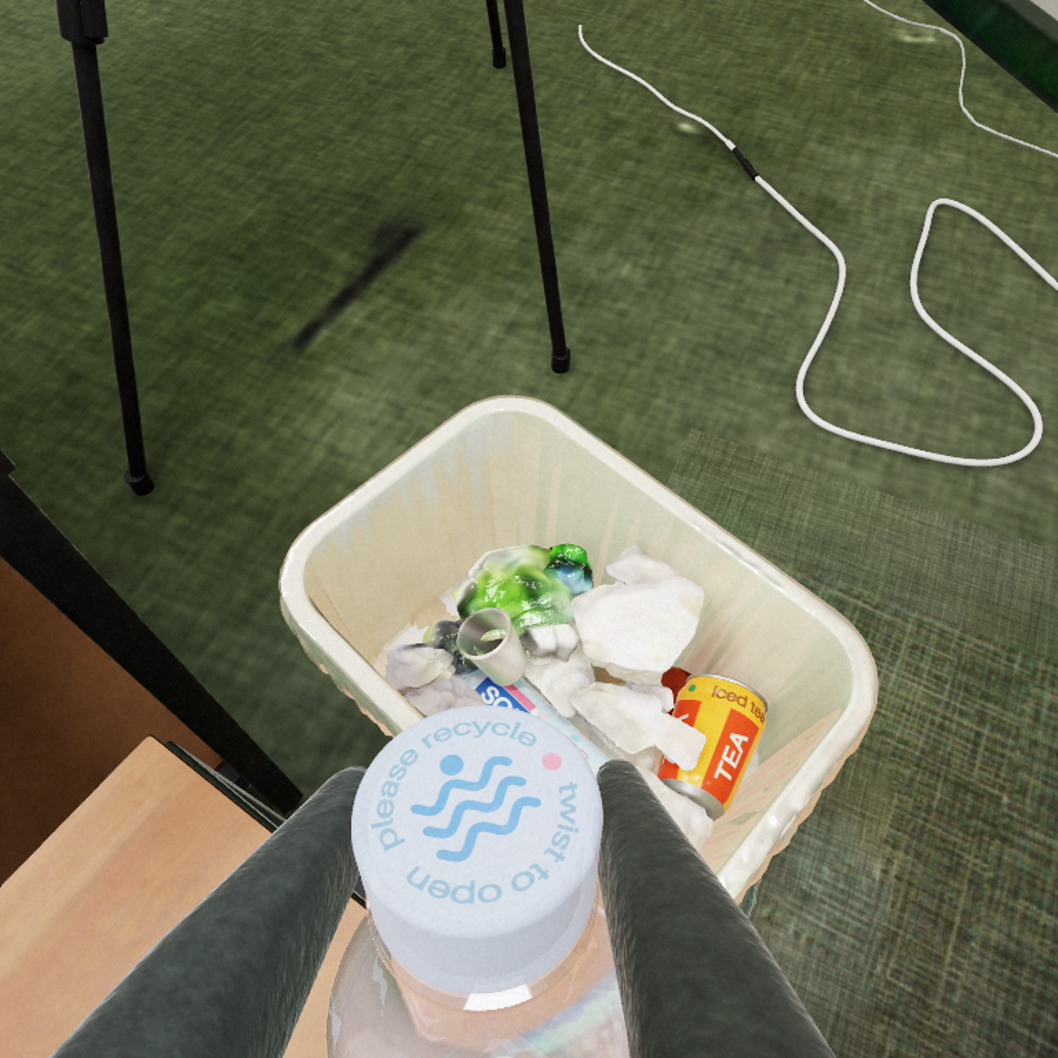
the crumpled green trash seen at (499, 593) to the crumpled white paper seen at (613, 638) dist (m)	0.097
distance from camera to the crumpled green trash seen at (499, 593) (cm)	57.4
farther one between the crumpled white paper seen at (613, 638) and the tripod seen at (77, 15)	tripod
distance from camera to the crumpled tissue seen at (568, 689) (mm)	556
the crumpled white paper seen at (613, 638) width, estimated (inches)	2.8
